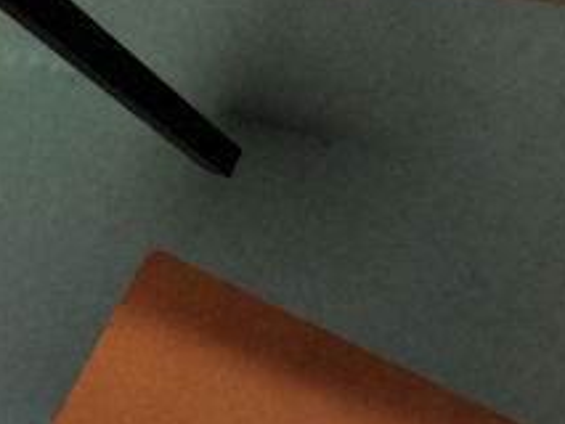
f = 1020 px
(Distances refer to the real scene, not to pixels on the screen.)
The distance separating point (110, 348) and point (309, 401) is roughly 16.0 centimetres.
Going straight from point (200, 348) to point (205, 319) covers 2.0 centimetres.
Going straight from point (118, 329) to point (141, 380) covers 4.4 centimetres.
